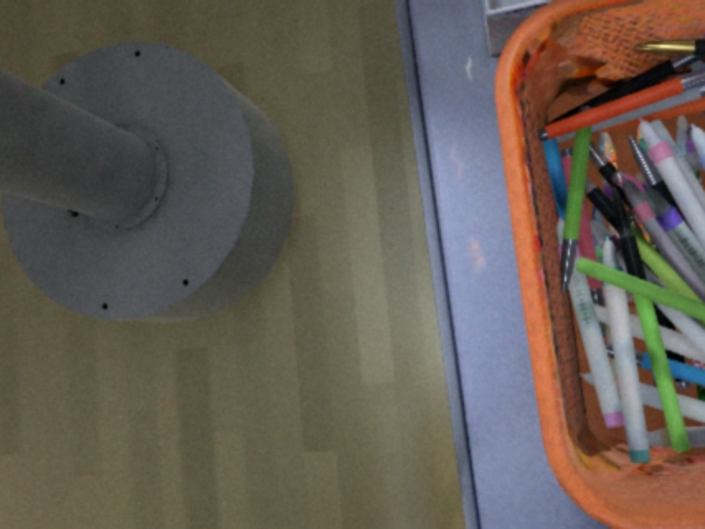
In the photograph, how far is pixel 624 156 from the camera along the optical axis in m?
0.43

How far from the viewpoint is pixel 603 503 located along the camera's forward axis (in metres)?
0.32

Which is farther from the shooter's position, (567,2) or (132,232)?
(132,232)

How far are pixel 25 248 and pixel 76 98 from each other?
294 mm

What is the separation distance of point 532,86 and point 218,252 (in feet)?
2.99

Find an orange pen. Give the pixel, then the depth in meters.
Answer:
[702,103], 0.386 meters

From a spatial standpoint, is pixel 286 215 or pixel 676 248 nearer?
pixel 676 248

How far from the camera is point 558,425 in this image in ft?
1.09

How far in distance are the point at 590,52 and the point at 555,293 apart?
0.13 m

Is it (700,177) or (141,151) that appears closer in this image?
(700,177)

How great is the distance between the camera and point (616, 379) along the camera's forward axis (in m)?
0.40

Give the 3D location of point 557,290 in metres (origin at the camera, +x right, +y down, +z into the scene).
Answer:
(0.111, 0.014, 0.387)

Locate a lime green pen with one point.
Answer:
[666, 275]

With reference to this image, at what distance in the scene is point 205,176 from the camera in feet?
4.11

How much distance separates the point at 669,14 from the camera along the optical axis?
1.186ft

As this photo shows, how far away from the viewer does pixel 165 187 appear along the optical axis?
49.66 inches

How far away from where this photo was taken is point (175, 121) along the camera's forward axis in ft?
4.19

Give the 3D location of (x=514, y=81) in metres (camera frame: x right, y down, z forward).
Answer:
(0.081, -0.091, 0.357)

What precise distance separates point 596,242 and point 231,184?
90.0 cm
